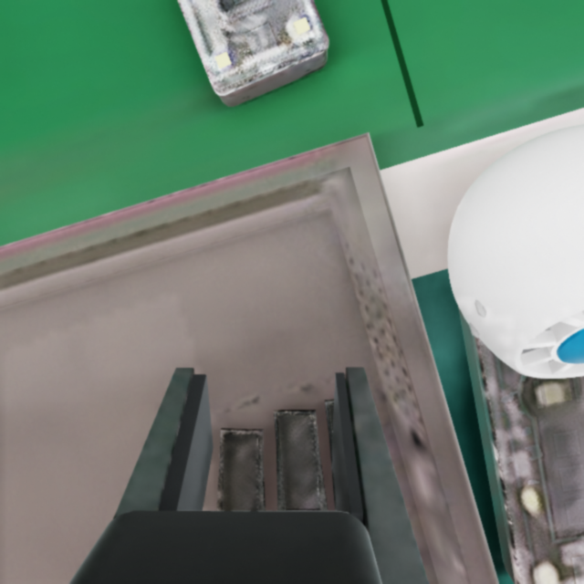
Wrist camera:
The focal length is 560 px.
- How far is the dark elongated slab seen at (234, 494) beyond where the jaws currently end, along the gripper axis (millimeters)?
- About 40 mm.
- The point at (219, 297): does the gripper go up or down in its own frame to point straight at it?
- Shift down.
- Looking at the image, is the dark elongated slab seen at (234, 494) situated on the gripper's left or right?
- Left, as far as I can tell.
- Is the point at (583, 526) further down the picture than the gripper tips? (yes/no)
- Yes.
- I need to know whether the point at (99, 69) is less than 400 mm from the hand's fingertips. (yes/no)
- yes
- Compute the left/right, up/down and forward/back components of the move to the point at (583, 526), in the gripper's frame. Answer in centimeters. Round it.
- It's 10 cm right, 6 cm down and 2 cm forward.
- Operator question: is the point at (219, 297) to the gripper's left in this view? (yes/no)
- yes
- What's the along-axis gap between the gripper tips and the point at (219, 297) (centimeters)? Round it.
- I'd say 7 cm.
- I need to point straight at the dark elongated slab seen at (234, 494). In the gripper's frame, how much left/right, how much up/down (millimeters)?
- Go 16 mm left and 73 mm down.
